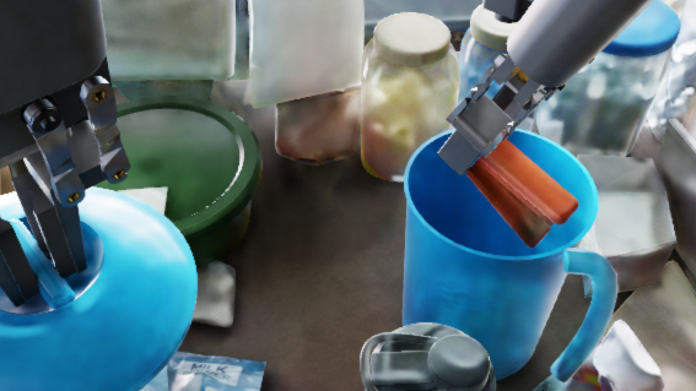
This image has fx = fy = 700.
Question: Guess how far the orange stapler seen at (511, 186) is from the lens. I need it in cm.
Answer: 48

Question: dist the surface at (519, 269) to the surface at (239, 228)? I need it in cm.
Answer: 30

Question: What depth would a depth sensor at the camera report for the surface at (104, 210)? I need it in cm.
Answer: 35

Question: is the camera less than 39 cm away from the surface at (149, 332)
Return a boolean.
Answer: true

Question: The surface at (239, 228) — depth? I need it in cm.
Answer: 67

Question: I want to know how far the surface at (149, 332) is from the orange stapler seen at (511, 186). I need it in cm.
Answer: 27

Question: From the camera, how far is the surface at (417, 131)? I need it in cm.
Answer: 69

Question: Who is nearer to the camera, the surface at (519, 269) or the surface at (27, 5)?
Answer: surface at (27, 5)

